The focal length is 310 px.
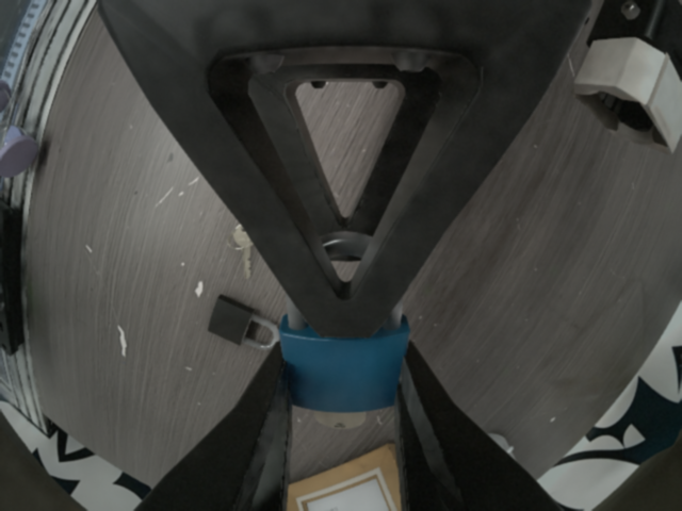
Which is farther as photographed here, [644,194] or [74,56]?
[644,194]

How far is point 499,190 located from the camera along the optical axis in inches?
7.70

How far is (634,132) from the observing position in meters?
0.064

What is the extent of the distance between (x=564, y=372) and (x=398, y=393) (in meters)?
0.267

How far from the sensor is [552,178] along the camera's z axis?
0.192m

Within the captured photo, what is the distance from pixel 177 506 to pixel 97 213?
0.815 ft

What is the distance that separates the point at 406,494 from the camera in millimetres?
74

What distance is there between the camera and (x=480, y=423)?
0.260m

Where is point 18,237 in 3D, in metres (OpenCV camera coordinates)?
(-0.337, -0.018, 0.202)

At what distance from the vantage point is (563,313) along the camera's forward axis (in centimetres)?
22.4

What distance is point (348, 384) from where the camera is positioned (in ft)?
0.293

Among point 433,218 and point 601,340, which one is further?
point 601,340

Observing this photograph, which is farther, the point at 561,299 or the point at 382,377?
the point at 561,299

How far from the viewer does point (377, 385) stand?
0.091m

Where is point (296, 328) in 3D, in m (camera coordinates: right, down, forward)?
(-0.012, 0.020, 0.085)

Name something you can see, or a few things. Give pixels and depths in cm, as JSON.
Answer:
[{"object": "black padlock", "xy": [232, 319], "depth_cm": 21.0}]

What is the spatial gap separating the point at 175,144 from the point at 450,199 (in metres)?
0.204

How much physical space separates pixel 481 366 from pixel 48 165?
427mm
